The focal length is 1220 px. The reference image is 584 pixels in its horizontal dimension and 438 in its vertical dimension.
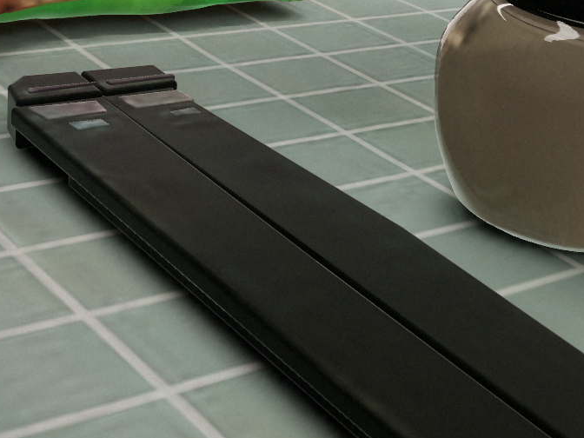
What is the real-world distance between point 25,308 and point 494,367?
0.116 m

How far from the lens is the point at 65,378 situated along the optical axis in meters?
0.277

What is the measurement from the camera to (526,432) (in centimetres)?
25.1

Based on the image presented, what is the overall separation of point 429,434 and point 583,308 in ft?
0.345

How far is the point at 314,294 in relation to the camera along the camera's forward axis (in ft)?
0.966

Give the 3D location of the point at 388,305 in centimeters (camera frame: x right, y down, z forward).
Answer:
(2.3, 2.1, 29.4)

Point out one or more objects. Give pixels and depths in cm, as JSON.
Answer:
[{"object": "black folded stand", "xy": [361, 300], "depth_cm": 29.4}, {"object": "jar", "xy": [530, 165], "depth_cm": 34.5}]

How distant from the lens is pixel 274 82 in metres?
0.478

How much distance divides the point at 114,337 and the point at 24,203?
0.255 ft

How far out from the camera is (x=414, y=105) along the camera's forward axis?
0.472 metres

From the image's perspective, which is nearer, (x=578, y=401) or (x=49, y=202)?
(x=578, y=401)

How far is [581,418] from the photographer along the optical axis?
0.258 meters

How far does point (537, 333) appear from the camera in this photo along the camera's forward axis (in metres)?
0.289

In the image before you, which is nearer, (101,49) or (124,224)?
(124,224)

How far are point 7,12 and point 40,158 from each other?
0.111 metres

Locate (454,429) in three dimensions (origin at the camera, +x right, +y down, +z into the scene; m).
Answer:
(0.033, 0.043, 0.249)

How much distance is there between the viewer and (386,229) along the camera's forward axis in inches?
13.06
